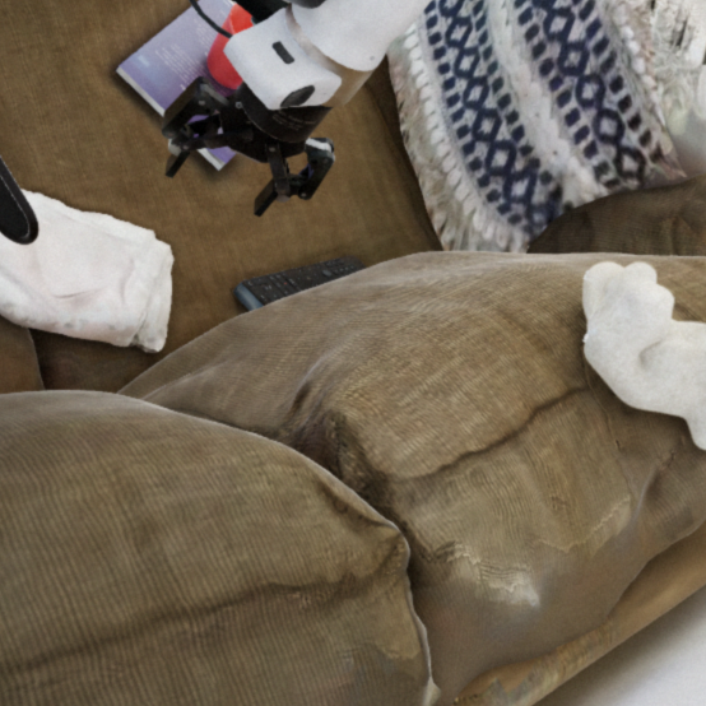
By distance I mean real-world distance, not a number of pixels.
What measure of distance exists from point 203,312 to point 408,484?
0.49m

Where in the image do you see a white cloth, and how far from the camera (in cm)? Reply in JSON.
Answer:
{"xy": [75, 251], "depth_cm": 104.7}

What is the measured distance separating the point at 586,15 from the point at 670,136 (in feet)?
0.53

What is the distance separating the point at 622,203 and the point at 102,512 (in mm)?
787

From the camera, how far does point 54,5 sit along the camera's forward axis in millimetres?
1148

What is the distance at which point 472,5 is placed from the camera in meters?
1.28

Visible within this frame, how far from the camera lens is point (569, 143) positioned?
118.7 centimetres

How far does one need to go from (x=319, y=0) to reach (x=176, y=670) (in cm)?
50.9

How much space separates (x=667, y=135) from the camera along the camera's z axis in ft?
3.65

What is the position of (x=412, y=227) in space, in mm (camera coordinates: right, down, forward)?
(73, -155, 1327)

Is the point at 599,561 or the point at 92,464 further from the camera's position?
the point at 599,561

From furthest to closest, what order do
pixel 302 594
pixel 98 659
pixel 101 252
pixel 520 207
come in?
pixel 520 207 → pixel 101 252 → pixel 302 594 → pixel 98 659

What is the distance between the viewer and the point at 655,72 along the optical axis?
1090 millimetres

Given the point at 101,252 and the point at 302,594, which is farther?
the point at 101,252

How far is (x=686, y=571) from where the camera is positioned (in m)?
0.84

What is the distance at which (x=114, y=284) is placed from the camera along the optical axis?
1035 millimetres

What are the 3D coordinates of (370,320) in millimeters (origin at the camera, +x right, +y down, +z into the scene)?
(14, -26, 852)

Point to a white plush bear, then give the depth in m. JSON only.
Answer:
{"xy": [640, 334], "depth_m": 0.769}

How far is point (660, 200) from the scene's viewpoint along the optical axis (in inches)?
45.87
